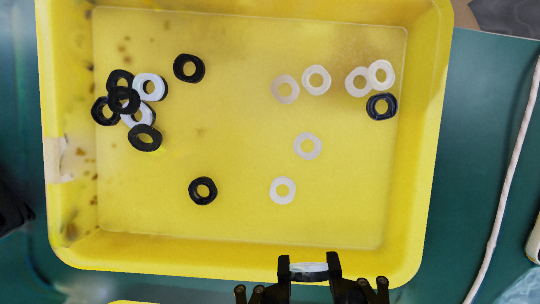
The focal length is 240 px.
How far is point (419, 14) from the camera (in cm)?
19.8
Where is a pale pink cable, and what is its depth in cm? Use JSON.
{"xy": [534, 91], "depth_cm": 21.1}
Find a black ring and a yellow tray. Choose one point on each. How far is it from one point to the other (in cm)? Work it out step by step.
Black ring: at (201, 181), depth ≈ 22.2 cm
Yellow tray: at (218, 116), depth ≈ 22.4 cm
Difference in the image plane ≈ 6.3 cm
Depth difference = 22.4 - 22.2 = 0.2 cm
Total distance = √(difference in the image plane² + depth difference²) = √(6.3² + 0.2²) = 6.3 cm
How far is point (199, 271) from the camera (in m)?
0.212
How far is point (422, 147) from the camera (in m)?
0.199
